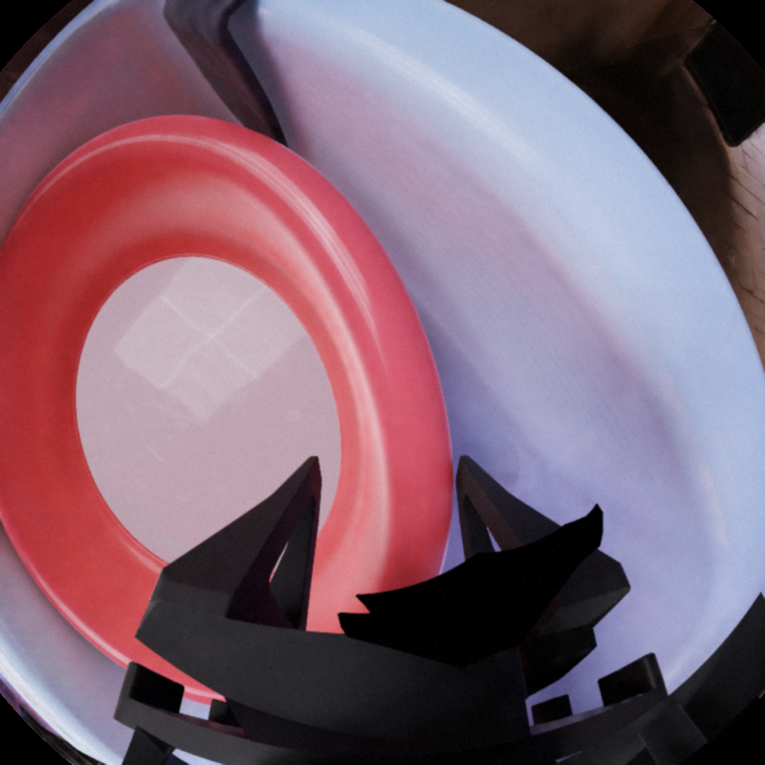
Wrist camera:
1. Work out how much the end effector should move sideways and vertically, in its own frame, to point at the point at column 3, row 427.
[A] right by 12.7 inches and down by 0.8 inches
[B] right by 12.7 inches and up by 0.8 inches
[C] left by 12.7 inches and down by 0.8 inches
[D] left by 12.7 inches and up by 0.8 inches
[C]
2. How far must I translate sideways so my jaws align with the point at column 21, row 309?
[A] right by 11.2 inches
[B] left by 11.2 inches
[B]
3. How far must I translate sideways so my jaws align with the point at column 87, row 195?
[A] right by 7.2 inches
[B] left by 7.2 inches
[B]
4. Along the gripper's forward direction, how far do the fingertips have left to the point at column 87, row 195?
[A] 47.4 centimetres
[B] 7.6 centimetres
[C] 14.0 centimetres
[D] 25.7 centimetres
[B]
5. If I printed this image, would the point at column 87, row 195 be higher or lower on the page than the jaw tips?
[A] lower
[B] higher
[B]
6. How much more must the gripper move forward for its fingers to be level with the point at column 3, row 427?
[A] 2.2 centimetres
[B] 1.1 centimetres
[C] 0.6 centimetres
[A]
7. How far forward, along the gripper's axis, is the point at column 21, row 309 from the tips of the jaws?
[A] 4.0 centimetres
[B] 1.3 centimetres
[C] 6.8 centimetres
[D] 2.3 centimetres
[C]
